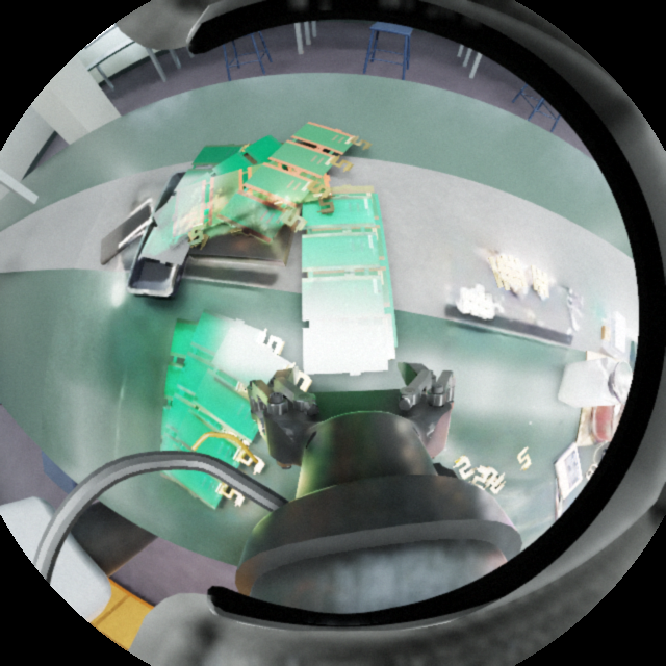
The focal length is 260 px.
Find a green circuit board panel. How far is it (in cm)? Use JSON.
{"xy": [362, 296], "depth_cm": 25.3}
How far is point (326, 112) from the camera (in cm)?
32.2
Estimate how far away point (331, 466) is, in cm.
6.5
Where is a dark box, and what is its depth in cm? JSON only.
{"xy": [219, 247], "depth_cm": 26.3}
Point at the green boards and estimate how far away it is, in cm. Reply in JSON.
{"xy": [252, 207], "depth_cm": 26.2}
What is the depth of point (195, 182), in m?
0.276
